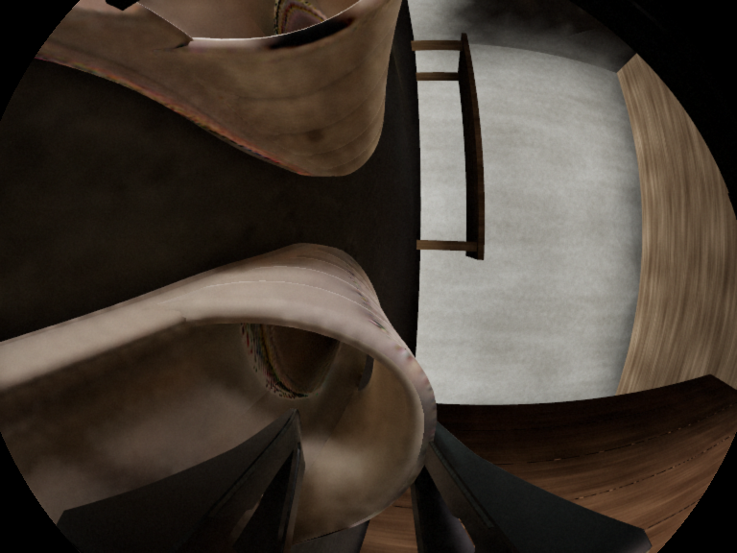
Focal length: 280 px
Which is nearer in depth, the point at <325, 425> or the point at <206, 421>? Reply in plain English.
Answer:
The point at <206, 421>, by the look of it.
Which is nearer in depth, the point at <561, 503> or the point at <303, 278>? Reply in plain English.
Answer:
The point at <561, 503>, by the look of it.
Which is nearer in depth, the point at <145, 176> or the point at <373, 262>? Reply in plain English.
Answer:
The point at <145, 176>, by the look of it.
If you stretched a string from the point at <325, 425> straight to the point at <145, 176>, how long would it be (centimeters)? A rough figure will do. Reply in plain English.
Answer:
16 cm or so.
Find the depth of the point at <203, 455>. [centimeters] A rough figure will do. Reply in plain English.
Answer:
It's roughly 6 cm from the lens.
